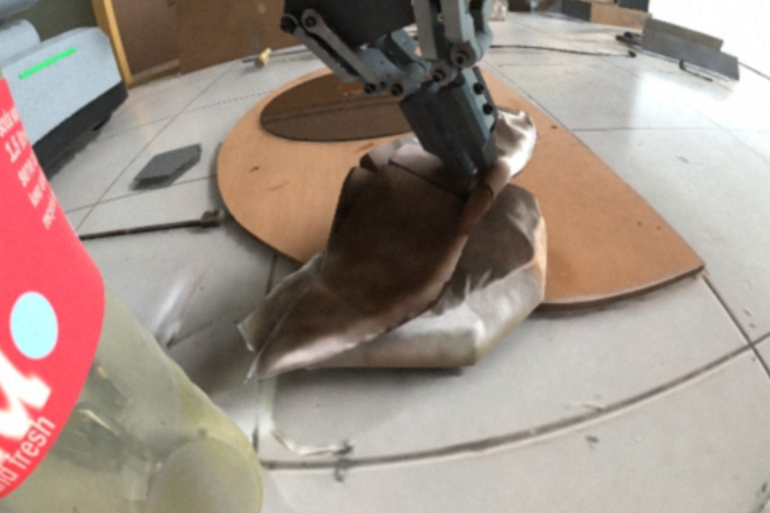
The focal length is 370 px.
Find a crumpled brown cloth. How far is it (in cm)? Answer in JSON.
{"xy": [453, 235], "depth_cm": 16.0}
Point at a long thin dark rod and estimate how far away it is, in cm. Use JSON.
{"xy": [210, 218], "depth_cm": 29.1}
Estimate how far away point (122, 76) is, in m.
0.98
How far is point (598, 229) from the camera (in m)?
0.25
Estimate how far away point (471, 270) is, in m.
0.19
